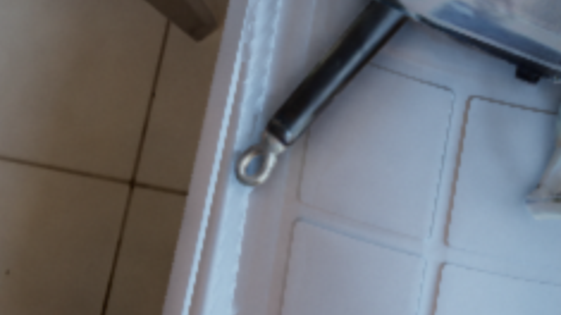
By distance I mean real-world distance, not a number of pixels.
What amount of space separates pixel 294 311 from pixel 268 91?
179mm

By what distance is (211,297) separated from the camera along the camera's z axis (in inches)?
22.41

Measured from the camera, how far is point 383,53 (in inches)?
22.49

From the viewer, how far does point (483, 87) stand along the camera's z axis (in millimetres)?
563

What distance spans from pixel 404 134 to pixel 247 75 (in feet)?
0.45

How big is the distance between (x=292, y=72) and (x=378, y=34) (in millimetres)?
80

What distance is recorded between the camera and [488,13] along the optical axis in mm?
479

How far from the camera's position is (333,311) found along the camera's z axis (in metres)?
0.57

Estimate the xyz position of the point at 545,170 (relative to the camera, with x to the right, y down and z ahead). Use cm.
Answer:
(21.8, 1.1, 55.3)

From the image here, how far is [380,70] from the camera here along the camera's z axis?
0.57 m

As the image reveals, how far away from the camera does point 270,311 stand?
57.4 cm

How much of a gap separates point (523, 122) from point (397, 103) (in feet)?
0.35

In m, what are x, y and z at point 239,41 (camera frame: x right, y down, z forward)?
(-0.032, -0.095, 0.571)

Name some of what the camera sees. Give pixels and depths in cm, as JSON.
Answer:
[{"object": "black handled pan", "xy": [297, 106], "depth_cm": 54.4}, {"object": "grey square container", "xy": [521, 22], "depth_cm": 46.7}]

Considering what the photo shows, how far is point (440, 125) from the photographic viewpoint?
0.56 meters
